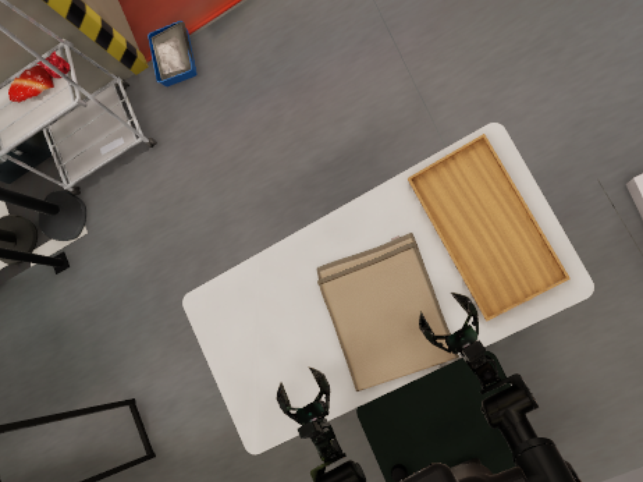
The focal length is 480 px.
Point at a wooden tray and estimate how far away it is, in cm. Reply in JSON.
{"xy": [466, 197], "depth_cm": 147.3}
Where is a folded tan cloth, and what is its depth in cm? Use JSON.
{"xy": [369, 284], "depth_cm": 152.8}
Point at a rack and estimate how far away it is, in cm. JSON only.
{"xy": [61, 105], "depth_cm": 224.6}
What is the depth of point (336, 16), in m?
2.445
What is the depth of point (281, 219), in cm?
246.3
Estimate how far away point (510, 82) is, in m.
2.231
